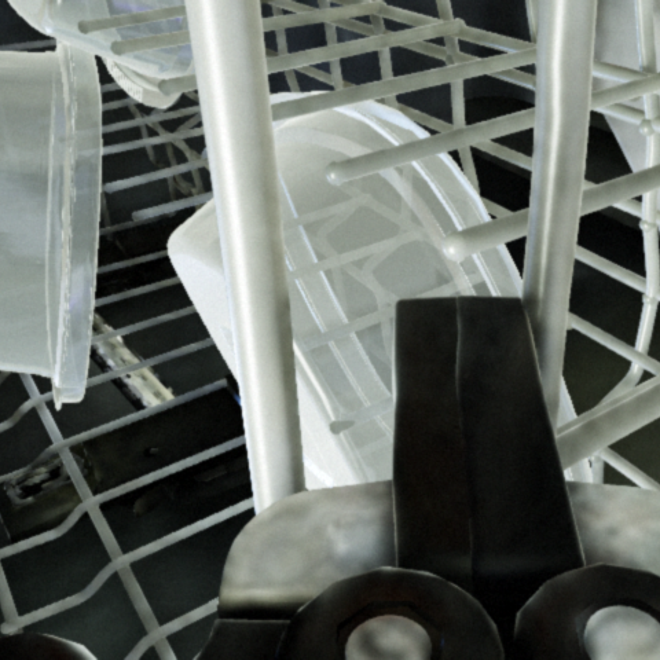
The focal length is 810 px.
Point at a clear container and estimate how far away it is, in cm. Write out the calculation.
Position in the image: (11, 245)
Opposite edges: (17, 52), (17, 372)
Size in pixels = 372 - 52 = 320 px
Real size ≈ 14.3 cm
Depth = focal length * real size / size in pixels = 810 * 14.3 / 320 = 36.2 cm
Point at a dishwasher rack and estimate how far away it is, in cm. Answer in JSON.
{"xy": [609, 40], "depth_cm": 24.9}
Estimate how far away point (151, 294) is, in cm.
57.2
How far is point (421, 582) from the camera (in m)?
0.045
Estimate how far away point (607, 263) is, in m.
0.246
